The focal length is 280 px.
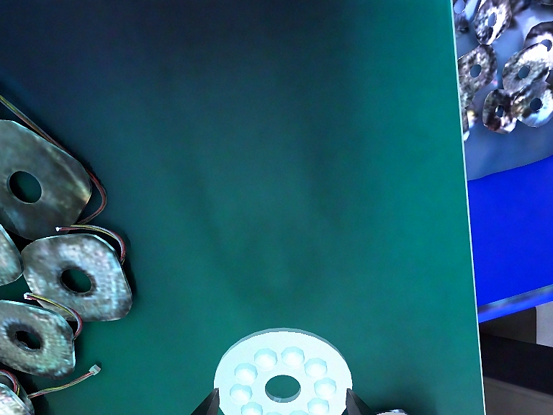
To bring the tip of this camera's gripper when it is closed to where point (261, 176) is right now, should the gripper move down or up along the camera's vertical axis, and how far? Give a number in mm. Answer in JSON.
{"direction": "up", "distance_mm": 96}

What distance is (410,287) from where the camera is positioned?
17.3 centimetres

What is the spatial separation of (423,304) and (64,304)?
0.718 ft

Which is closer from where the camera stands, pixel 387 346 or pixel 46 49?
pixel 46 49

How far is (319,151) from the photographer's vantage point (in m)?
0.15

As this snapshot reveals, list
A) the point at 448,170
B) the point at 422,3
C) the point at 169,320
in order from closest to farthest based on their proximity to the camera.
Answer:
the point at 422,3 → the point at 448,170 → the point at 169,320

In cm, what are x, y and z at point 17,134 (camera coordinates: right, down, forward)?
(-12.7, -3.6, 13.7)

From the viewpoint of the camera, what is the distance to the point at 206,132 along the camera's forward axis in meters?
0.14

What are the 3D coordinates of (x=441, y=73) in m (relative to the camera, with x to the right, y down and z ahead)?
(0.081, -0.066, 0.137)

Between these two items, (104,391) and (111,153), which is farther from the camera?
(104,391)

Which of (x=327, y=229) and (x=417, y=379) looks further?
(x=417, y=379)

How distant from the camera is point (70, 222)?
0.495ft

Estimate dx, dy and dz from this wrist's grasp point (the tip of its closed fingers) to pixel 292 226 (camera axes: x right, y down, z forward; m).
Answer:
(0.007, -0.068, 0.040)

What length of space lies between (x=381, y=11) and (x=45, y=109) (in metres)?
0.17

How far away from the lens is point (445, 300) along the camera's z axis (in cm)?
17.6

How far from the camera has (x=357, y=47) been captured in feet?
0.44

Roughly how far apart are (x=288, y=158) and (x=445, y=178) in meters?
0.09

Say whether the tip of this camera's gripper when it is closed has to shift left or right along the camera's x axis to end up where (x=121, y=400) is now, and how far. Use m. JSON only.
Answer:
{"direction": "left", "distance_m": 0.113}

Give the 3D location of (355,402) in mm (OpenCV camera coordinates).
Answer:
(30, 73, 105)

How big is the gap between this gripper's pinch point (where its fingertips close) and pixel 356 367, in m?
0.09

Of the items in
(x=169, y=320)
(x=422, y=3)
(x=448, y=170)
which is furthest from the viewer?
(x=169, y=320)

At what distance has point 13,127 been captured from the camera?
0.14m

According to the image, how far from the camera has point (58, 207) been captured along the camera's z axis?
0.15 m

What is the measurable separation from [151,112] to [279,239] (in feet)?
0.31

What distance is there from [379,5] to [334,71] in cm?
3.4

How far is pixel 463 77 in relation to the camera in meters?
0.40

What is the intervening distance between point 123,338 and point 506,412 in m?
0.70
